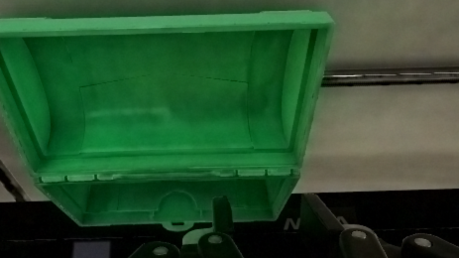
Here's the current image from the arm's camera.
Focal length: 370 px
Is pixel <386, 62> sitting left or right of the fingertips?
right
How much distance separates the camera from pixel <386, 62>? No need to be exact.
20 cm
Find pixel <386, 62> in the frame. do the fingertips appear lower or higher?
lower
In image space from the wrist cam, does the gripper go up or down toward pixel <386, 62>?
up
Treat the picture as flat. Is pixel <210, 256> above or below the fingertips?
below
